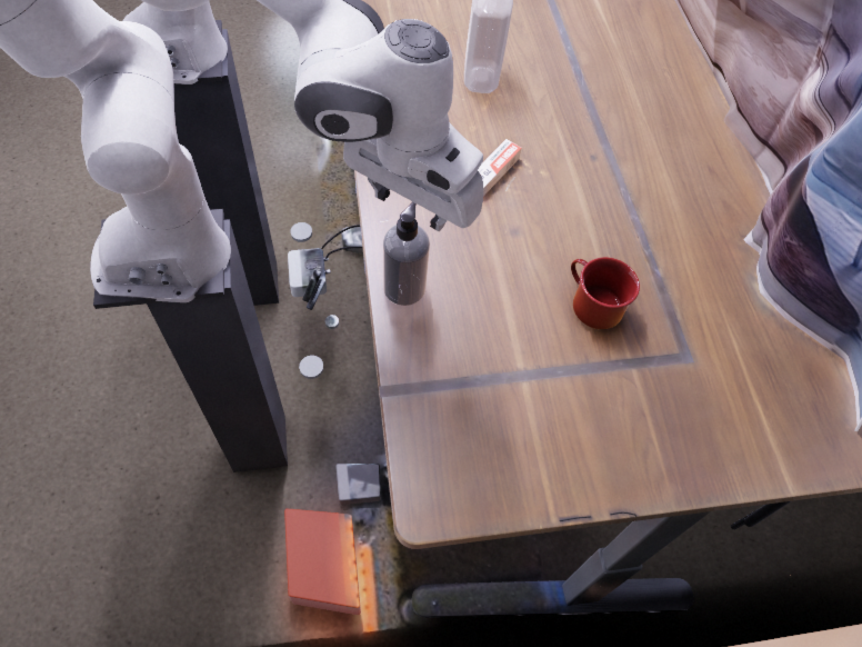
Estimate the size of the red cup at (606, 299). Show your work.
Actual size ~ 11.4 cm
Opposite edges: (604, 256), (608, 328)
Size in pixels = sqrt((608 - 604)**2 + (328 - 256)**2) = 72 px
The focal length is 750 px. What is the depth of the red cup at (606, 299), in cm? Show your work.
Depth = focal length * actual size / size in pixels = 750 * 11.4 / 72 = 118.8 cm
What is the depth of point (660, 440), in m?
1.091
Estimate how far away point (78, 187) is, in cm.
243.5
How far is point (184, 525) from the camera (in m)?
1.868
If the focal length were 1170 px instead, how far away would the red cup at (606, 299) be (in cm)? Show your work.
Depth = focal length * actual size / size in pixels = 1170 * 11.4 / 72 = 185.2 cm
